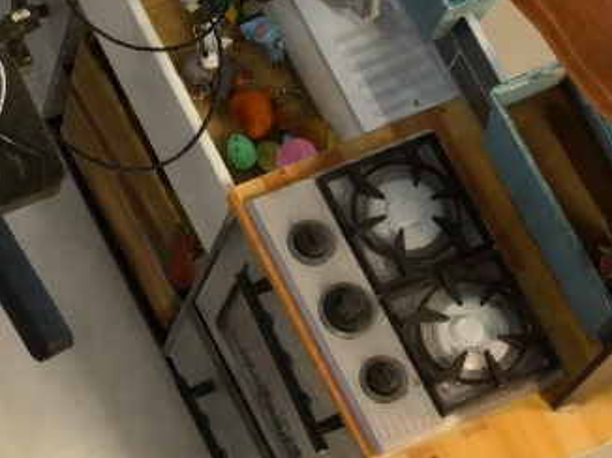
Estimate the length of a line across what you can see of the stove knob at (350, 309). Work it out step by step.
Real span: about 4.8 cm
Opposite edges: (322, 309), (371, 309)
Span in pixels = 371 - 322 = 49 px
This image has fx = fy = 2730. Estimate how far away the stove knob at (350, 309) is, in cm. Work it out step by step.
Depth = focal length * real span / span in pixels = 2730 * 4.8 / 49 = 267.4 cm
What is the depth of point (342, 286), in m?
2.748
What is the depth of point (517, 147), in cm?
266.6
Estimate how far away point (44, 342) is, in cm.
224.6
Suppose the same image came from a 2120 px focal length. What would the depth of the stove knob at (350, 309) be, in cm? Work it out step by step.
Depth = focal length * real span / span in pixels = 2120 * 4.8 / 49 = 207.7 cm
